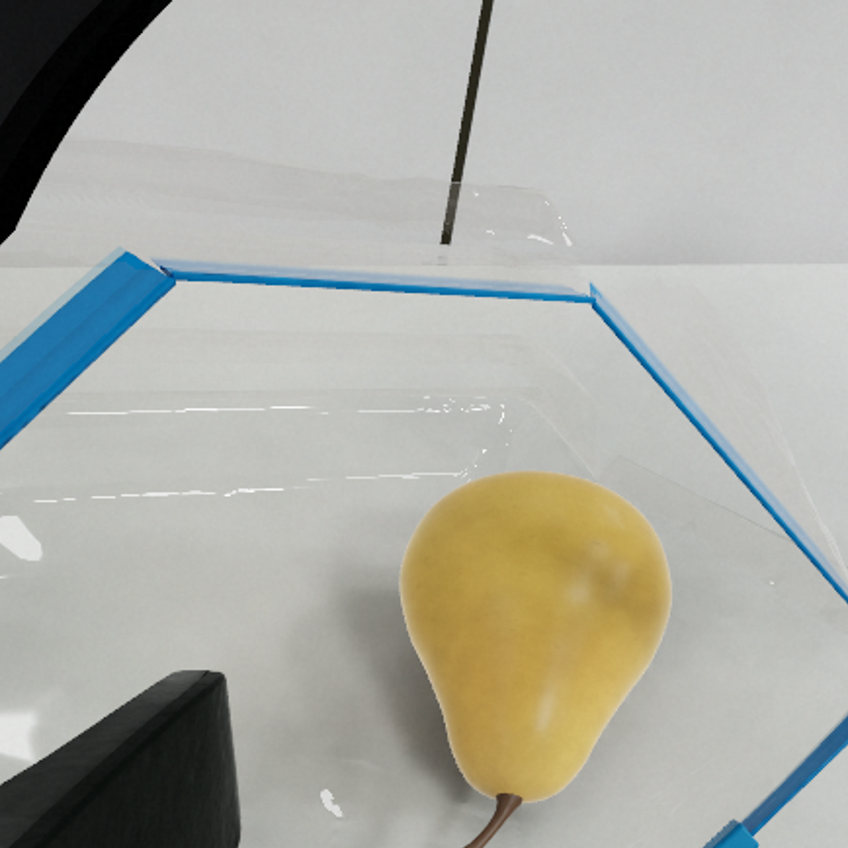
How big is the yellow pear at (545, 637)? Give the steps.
True span ≈ 7.9 cm
Endpoints: (509, 470), (576, 773)
Span in the image = √((576 - 509)² + (773 - 470)²) = 310 px
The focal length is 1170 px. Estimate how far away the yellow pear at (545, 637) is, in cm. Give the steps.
Depth = focal length · true span / span in the image = 1170 · 7.9 / 310 = 29.8 cm
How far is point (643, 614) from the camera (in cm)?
30.1
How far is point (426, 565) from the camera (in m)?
0.303
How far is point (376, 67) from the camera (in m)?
0.463
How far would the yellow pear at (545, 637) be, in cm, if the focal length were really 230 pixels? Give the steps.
Depth = focal length · true span / span in the image = 230 · 7.9 / 310 = 5.9 cm
